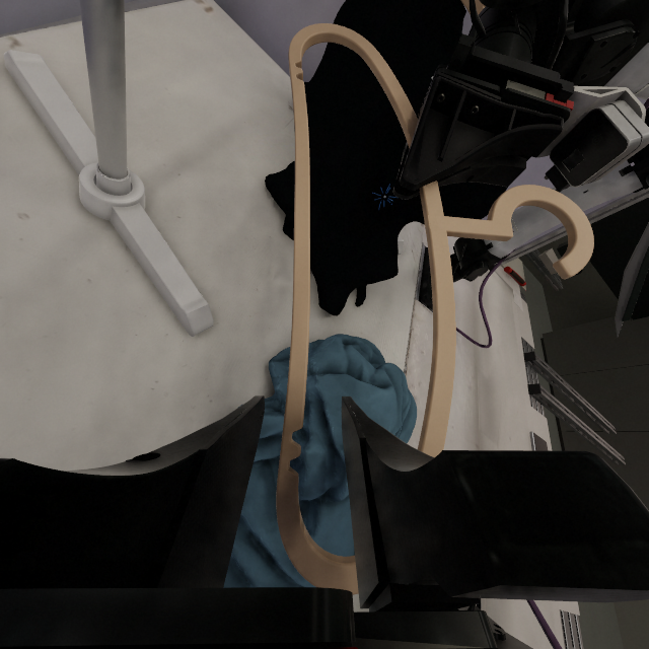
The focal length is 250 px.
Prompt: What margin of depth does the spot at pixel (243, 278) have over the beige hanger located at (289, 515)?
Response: 23.7 centimetres

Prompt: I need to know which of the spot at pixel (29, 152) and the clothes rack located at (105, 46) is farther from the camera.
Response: The spot at pixel (29, 152)

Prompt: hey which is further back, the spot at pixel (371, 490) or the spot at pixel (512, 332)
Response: The spot at pixel (512, 332)

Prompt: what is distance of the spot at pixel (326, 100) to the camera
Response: 47.4 centimetres

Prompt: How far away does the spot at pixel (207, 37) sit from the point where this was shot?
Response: 49.2 centimetres

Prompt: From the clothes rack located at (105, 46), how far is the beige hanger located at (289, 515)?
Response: 33.0 centimetres

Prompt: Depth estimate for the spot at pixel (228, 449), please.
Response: 8.9 centimetres

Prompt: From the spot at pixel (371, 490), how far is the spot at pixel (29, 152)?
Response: 45.6 centimetres

